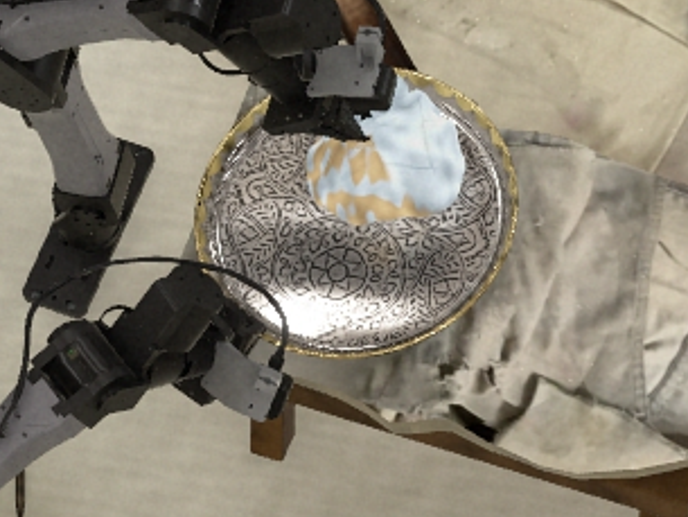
[INFO] depth of point (224,380): 4.39 m.
[INFO] depth of point (483,294): 4.49 m.
[INFO] depth of point (542,301): 4.49 m.
[INFO] depth of point (168,323): 4.27 m.
[INFO] depth of point (524,409): 4.45 m.
[INFO] depth of point (328,285): 4.51 m.
[INFO] estimated depth of point (55,132): 4.62 m.
